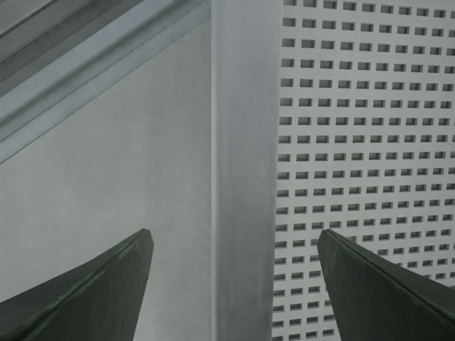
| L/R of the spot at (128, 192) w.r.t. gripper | left |
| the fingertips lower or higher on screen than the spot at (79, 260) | higher |
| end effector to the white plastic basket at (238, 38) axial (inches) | 0.4 |
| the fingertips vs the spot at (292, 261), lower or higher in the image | higher |
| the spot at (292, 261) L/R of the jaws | right |
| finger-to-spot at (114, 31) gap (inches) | 5.6 |
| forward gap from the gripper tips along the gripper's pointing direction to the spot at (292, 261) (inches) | 1.5 |
